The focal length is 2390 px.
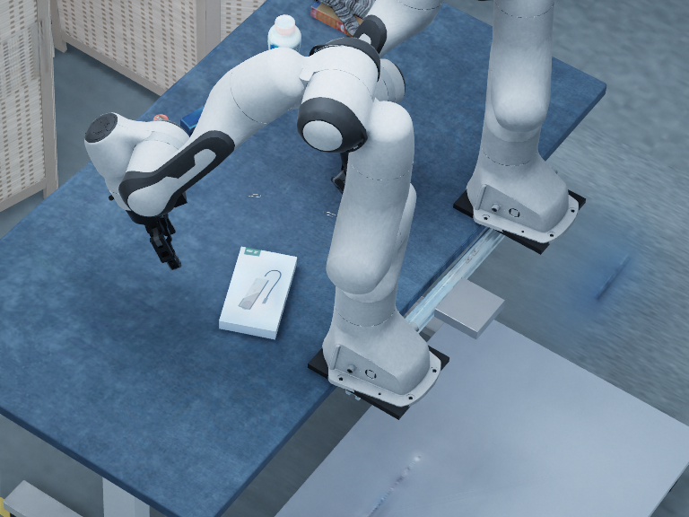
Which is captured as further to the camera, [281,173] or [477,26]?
[477,26]

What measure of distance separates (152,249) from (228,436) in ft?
1.540

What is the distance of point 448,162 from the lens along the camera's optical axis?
4.781 metres

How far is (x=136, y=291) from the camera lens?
14.817 feet

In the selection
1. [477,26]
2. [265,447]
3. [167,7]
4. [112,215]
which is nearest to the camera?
[265,447]

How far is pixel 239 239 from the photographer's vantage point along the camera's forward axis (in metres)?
4.617

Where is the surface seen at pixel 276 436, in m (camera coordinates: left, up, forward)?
(0.122, -0.321, 4.311)

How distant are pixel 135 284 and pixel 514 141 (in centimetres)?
76.7

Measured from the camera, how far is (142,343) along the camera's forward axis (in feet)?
14.549

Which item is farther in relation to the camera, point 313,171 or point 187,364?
point 313,171

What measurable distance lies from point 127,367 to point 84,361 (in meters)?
0.081

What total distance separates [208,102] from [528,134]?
0.771 meters

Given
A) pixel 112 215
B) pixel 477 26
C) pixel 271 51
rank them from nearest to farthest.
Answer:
1. pixel 271 51
2. pixel 112 215
3. pixel 477 26

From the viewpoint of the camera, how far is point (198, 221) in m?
4.641

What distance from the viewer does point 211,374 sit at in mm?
4395

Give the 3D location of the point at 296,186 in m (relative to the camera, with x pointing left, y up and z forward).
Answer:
(0.095, 0.142, 4.716)

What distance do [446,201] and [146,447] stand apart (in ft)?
2.741

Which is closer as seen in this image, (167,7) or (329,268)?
(329,268)

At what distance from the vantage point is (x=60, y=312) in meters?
4.471

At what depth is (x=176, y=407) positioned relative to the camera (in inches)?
170.94

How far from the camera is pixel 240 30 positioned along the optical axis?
4998mm

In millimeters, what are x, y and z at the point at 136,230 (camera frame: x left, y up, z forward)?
(401, 55, 4617)

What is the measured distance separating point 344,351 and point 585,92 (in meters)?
0.925
